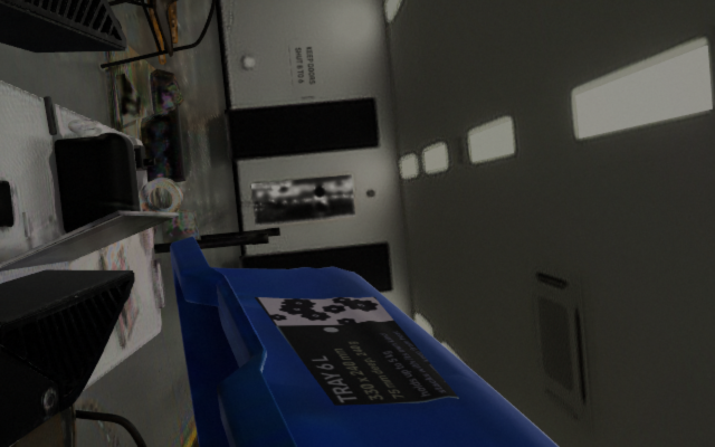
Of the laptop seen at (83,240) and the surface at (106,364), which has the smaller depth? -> The laptop seen at (83,240).
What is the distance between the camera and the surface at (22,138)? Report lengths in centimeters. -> Roughly 121.7 cm.
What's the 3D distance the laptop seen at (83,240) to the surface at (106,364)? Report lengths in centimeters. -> Roughly 54.0 cm.
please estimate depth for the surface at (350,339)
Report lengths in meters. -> Roughly 0.212 m.
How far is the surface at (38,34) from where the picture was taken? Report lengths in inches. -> Roughly 6.2 in.
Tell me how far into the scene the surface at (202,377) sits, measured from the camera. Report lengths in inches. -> Roughly 12.4 in.
